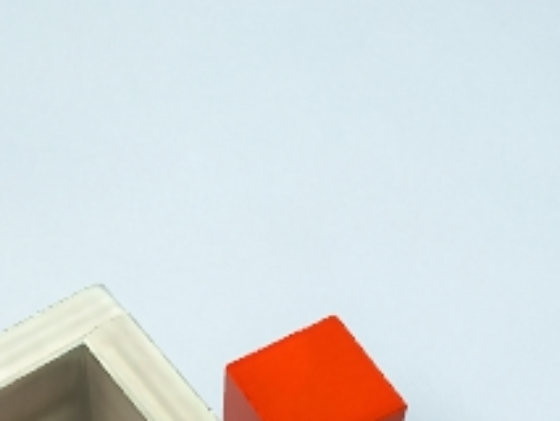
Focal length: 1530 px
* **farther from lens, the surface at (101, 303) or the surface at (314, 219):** surface at (314, 219)
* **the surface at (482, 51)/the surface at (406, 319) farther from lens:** surface at (482, 51)
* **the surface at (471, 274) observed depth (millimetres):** 434
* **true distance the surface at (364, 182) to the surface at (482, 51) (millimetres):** 72
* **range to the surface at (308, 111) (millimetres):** 475
